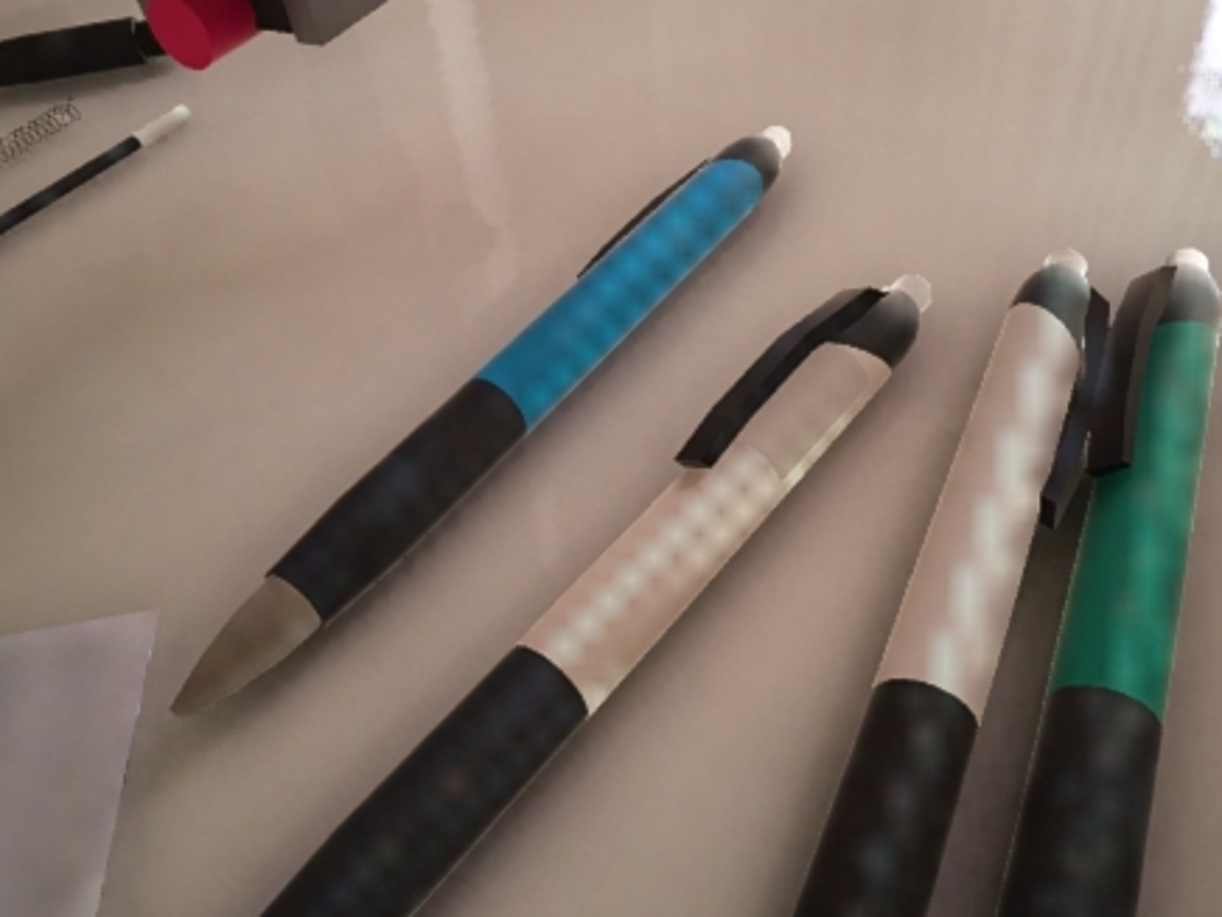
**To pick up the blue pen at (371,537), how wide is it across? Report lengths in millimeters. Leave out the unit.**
10

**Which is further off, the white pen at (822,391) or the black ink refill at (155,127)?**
black ink refill

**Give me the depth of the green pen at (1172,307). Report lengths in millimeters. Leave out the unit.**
138

